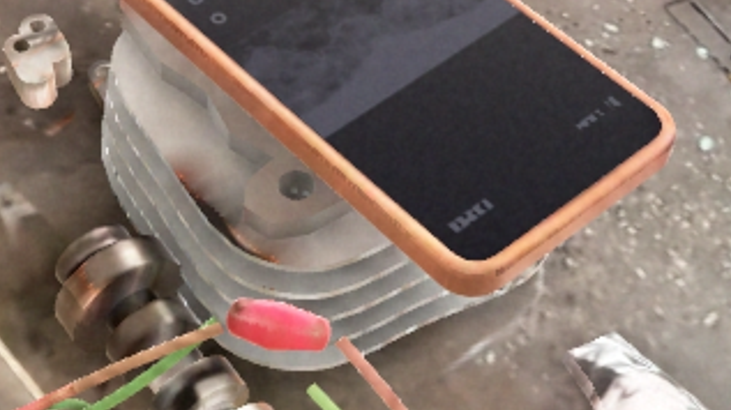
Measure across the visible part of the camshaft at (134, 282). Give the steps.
Physical span ≈ 4.1 cm
Endpoints: (55, 315), (180, 264)
Span in pixels = √((180 - 55)² + (315 - 264)²) = 135 px
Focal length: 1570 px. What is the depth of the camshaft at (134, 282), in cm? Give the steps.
Depth = focal length · physical span / span in pixels = 1570 · 4.1 / 135 = 47.7 cm
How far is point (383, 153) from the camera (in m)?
0.406
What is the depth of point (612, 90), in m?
0.420
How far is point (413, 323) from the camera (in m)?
0.478
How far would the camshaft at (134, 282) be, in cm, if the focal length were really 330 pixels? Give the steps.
Depth = focal length · physical span / span in pixels = 330 · 4.1 / 135 = 10.0 cm
